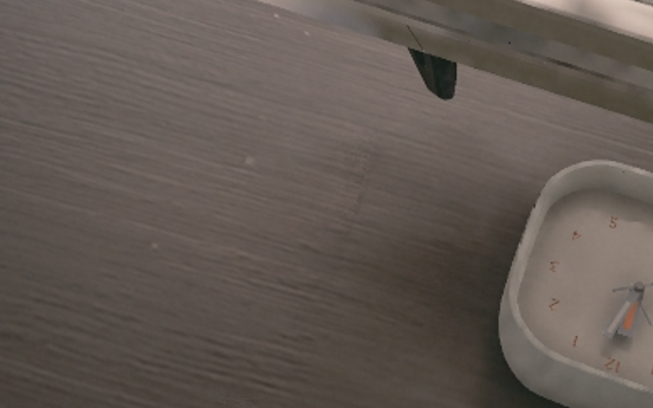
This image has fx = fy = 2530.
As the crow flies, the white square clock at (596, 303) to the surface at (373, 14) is 393 millimetres.
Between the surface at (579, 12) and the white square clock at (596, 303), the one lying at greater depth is the white square clock at (596, 303).
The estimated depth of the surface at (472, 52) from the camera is 580 millimetres.
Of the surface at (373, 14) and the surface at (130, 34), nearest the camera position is the surface at (373, 14).
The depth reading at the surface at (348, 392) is 966 millimetres.
